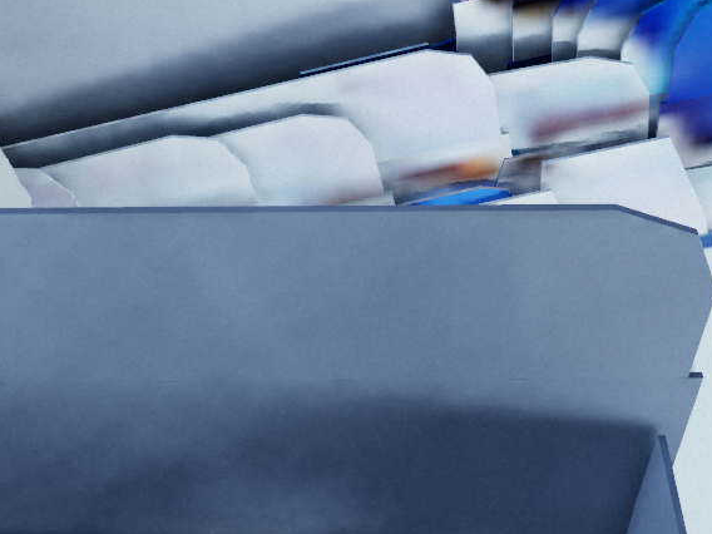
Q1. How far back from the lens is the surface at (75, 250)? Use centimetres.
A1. about 7.8 centimeters

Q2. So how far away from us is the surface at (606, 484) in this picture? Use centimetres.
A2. about 9.5 centimeters

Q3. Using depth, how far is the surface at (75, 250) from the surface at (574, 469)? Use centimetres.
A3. about 3.3 centimeters

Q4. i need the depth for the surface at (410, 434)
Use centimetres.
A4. about 9.0 centimeters

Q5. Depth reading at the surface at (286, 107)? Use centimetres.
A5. about 16.9 centimeters

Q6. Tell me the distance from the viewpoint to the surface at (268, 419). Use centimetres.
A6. about 8.9 centimeters

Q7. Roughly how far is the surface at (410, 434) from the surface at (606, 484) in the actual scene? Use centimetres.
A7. about 1.3 centimeters

